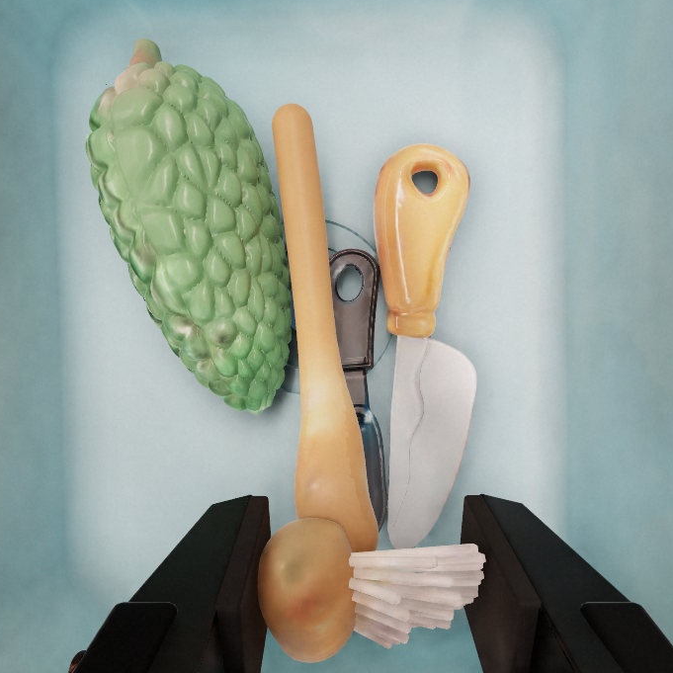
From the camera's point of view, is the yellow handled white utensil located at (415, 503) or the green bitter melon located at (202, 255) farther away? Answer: the yellow handled white utensil
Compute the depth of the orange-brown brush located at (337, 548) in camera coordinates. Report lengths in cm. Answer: approx. 7.3 centimeters
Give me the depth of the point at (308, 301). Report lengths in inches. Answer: approx. 4.3 inches
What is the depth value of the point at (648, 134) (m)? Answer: approx. 0.103 meters
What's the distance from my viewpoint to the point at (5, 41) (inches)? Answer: approx. 5.2 inches
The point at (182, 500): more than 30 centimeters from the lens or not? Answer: no
